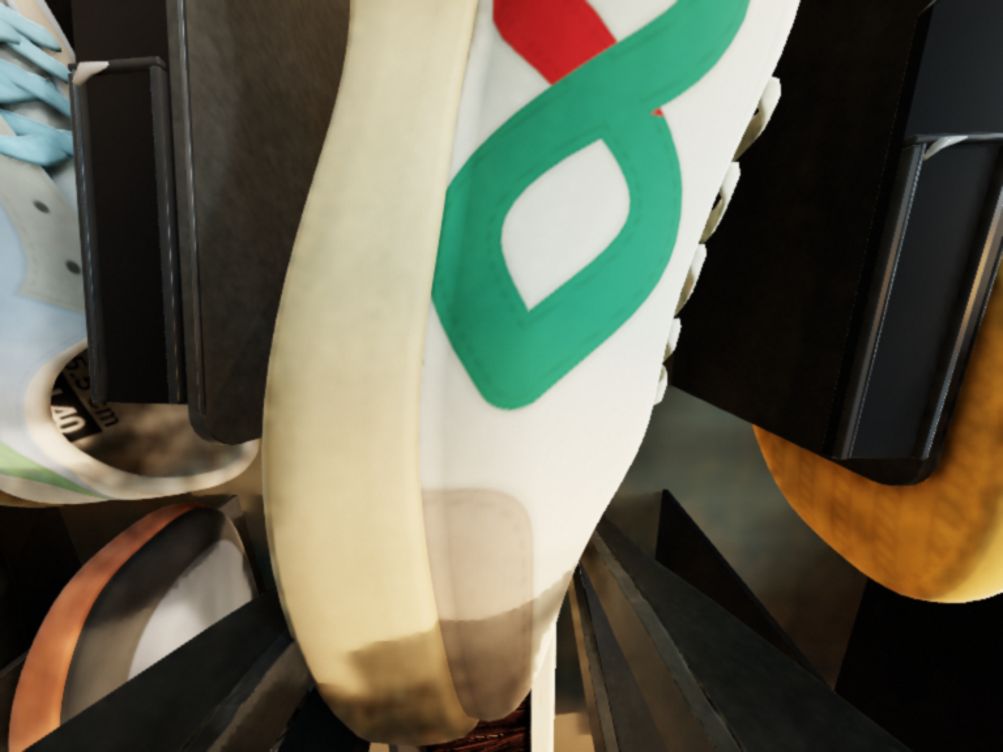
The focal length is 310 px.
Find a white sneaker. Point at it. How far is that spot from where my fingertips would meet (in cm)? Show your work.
Where the fingertips would meet: at (485, 508), depth ≈ 9.3 cm
White sneaker: at (412, 330), depth ≈ 3.8 cm
Ahead = object depth - fingertip depth = 3.8 - 9.3 = -5.5 cm
Right of the fingertips ≈ -0.6 cm
Down from the fingertips ≈ -4.6 cm
Straight-line distance = √(ahead² + right² + down²) = √((-5.5)² + (-0.6)² + (-4.6)²) = 7.2 cm
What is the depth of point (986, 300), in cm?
7.3
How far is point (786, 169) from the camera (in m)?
0.122
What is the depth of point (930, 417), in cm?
7.9
